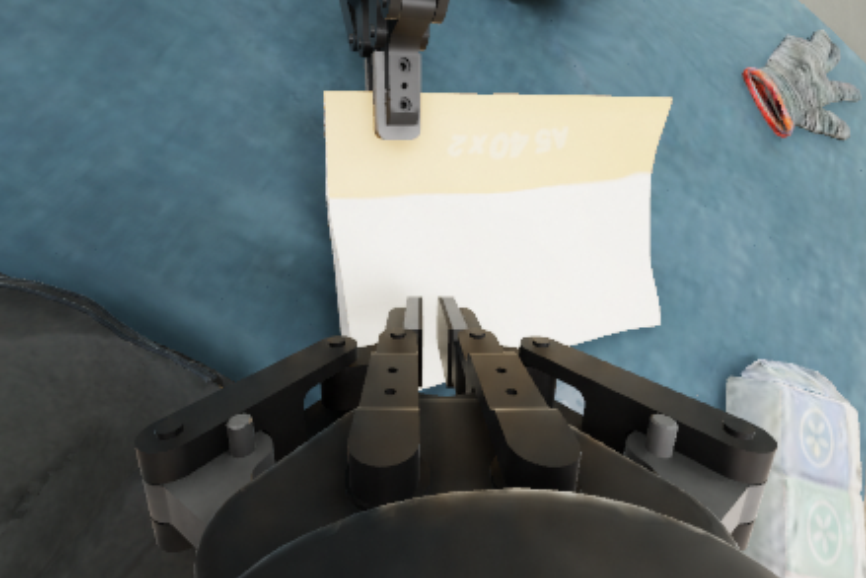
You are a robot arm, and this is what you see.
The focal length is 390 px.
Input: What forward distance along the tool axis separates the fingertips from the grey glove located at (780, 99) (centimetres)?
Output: Roughly 24.7 centimetres ahead of the tips.
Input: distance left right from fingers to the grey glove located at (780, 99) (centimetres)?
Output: 34.0 centimetres to the right, approximately.
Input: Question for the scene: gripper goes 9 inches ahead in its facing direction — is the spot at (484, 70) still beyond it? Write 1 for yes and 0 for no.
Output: 0
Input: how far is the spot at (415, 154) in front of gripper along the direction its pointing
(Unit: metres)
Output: 0.059 metres more.
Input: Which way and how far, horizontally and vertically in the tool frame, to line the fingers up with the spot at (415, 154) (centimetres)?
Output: The alignment correction needed for the spot at (415, 154) in gripper coordinates is 0.6 centimetres to the left and 6.8 centimetres up.
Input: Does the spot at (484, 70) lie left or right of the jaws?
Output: Right.
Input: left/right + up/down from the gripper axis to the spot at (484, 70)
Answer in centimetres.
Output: Move 4.6 centimetres to the right and 13.0 centimetres up.
